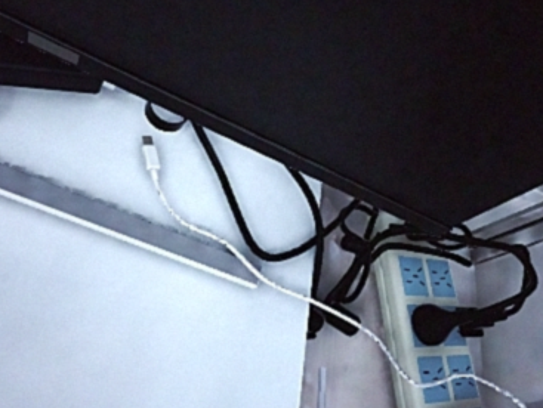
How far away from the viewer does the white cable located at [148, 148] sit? 33.9 cm
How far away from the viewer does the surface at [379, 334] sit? 45.5 cm
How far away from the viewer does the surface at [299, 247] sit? 37.3 cm
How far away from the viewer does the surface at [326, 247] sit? 46.4 cm
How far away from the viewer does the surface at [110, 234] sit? 30.6 cm
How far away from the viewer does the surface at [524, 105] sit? 22.1 cm
